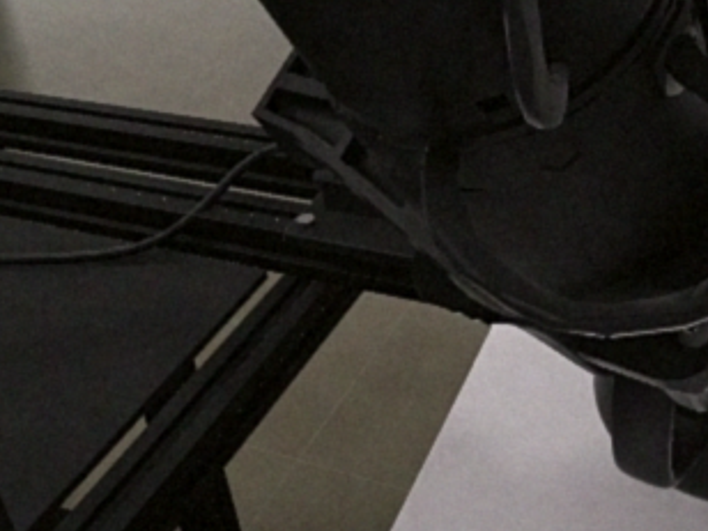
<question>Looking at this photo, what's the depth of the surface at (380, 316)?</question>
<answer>177.0 cm</answer>
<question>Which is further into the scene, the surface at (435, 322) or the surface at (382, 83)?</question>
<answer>the surface at (435, 322)</answer>
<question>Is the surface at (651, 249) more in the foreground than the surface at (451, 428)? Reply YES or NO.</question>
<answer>YES</answer>
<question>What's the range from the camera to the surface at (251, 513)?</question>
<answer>146.6 cm</answer>
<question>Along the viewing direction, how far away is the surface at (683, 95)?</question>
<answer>15.9 cm</answer>
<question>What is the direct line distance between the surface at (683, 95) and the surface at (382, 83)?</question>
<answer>4.8 cm</answer>
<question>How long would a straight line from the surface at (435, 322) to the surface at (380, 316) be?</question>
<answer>9.2 cm</answer>
